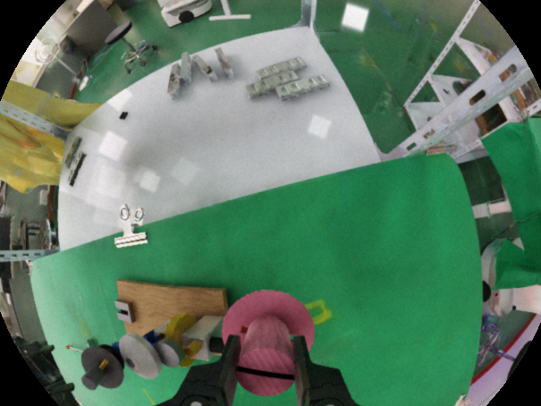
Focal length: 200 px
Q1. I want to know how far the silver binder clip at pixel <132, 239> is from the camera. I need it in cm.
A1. Maybe 25.4 cm.

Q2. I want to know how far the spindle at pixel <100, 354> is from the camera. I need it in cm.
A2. Maybe 9.1 cm.

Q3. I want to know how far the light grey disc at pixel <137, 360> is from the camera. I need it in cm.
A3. Maybe 10.5 cm.

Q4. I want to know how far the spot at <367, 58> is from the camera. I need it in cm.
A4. Maybe 120.7 cm.

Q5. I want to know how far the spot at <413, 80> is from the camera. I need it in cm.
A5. Maybe 114.4 cm.

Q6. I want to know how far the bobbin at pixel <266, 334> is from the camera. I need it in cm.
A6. Maybe 8.8 cm.

